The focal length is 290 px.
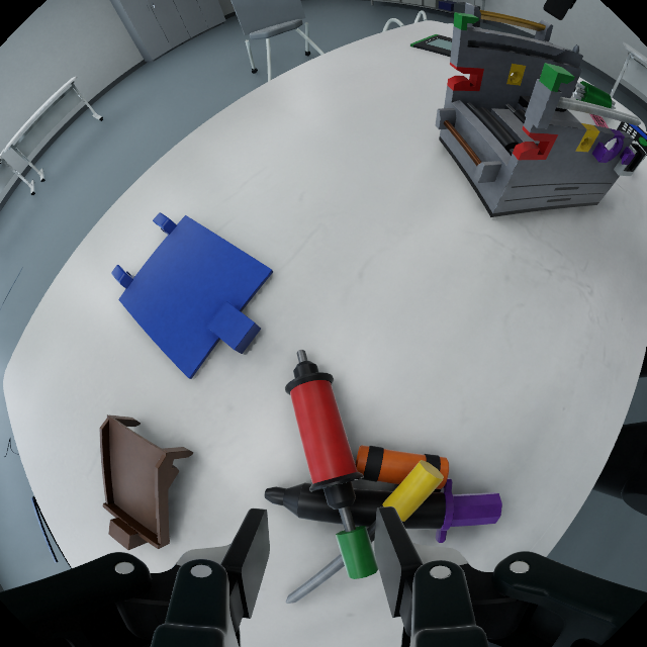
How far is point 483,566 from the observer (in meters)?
0.133

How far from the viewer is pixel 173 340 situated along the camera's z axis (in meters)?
0.214

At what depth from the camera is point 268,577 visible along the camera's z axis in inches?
6.01

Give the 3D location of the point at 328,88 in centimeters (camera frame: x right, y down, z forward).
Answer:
(0.6, -32.6, 31.5)

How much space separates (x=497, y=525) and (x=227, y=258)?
11.43 inches

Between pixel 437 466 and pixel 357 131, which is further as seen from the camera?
pixel 357 131

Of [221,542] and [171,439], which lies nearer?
[221,542]

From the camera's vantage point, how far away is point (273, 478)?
0.178 meters

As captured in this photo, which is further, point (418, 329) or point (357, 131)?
point (357, 131)

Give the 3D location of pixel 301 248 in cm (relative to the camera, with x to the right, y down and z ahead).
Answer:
(-1.8, -6.1, 23.1)

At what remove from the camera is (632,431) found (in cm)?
21.5

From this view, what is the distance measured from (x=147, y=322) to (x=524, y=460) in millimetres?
314

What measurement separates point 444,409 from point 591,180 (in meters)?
0.251

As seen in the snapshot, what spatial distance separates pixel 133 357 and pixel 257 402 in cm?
12.9

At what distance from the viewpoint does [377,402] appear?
18.5 centimetres

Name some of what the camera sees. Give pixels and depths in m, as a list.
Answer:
- tray (142,493): 0.164 m
- yellow cylinder (425,478): 0.125 m
- red roller (308,407): 0.159 m
- cover (205,291): 0.223 m

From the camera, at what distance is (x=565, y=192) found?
183mm

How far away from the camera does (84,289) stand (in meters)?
0.265
